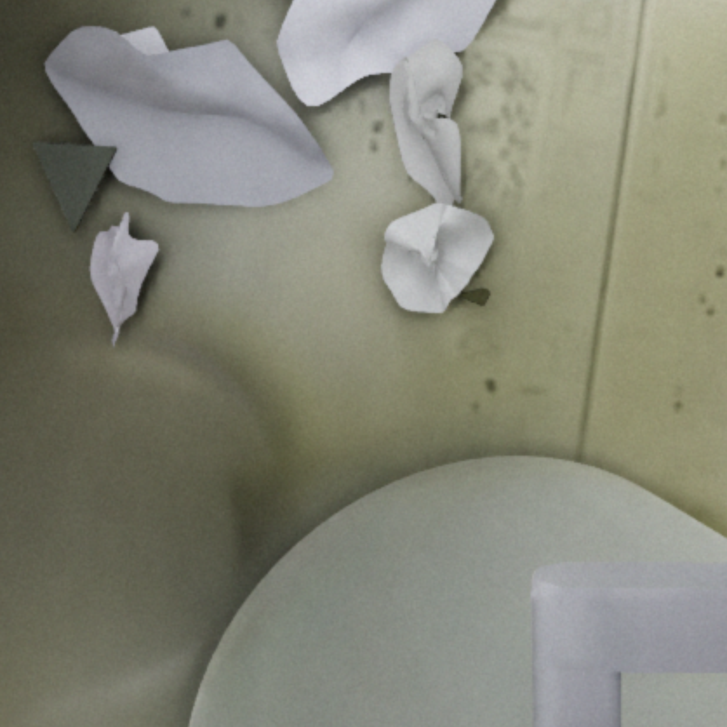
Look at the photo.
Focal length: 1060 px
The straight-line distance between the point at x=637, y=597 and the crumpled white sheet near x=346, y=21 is 15.8 inches.
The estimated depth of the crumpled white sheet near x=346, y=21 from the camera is 17.9 inches.
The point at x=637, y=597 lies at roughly 3.7 inches from the camera.
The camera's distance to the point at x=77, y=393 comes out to 19.6 inches.
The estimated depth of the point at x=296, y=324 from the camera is 19.8 inches.
